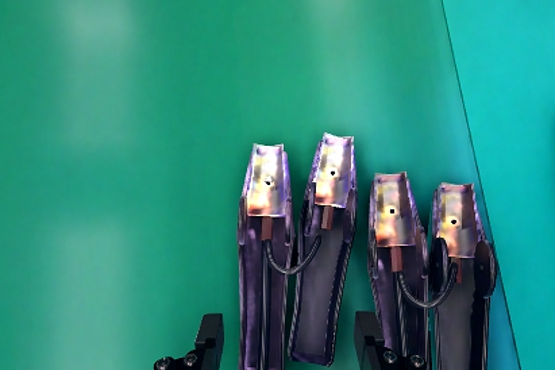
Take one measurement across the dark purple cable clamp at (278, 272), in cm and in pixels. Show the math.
Physical span ≈ 5.3 cm
Endpoints: (239, 272), (347, 272)
Span in pixels = 347 - 239 = 108 px
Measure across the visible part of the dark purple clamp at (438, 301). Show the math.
Physical span ≈ 5.5 cm
Endpoints: (374, 298), (490, 304)
Span in pixels = √((490 - 374)² + (304 - 298)²) = 116 px
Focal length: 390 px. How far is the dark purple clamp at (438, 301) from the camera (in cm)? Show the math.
Distance from the camera = focal length × physical span / span in pixels = 390 × 5.5 / 116 = 18.5 cm
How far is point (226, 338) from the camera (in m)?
0.204
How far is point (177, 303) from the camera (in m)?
0.208
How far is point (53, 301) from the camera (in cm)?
20.8
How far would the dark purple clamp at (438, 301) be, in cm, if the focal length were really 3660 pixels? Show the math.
Distance from the camera = focal length × physical span / span in pixels = 3660 × 5.5 / 116 = 173.5 cm
